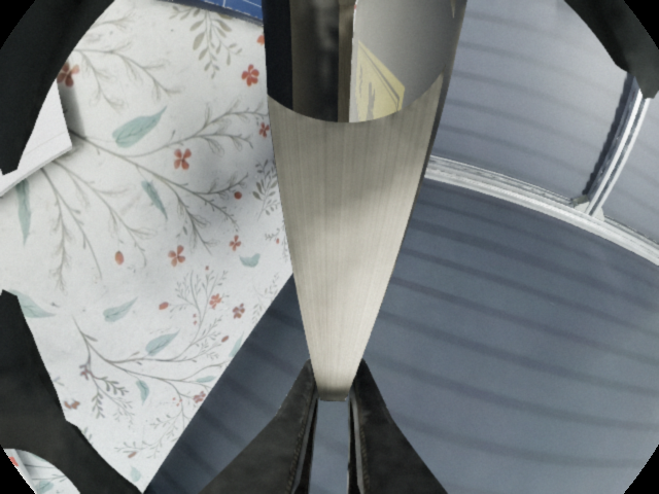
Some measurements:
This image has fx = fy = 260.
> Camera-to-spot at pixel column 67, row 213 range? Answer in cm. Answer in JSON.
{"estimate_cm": 8.1}
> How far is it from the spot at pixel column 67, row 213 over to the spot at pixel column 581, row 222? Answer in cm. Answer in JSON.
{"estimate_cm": 69.6}
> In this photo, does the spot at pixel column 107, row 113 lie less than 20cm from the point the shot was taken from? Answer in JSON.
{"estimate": true}
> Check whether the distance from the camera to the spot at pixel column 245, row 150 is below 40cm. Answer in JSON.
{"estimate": true}
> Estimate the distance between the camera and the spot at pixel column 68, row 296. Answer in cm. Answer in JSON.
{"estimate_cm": 8.8}
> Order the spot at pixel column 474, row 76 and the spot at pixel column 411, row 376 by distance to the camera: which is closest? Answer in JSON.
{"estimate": "spot at pixel column 411, row 376"}
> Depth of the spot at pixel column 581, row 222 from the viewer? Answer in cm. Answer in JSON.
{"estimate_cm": 36.2}
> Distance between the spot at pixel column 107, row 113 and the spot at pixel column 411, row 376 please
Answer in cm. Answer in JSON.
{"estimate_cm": 34.4}
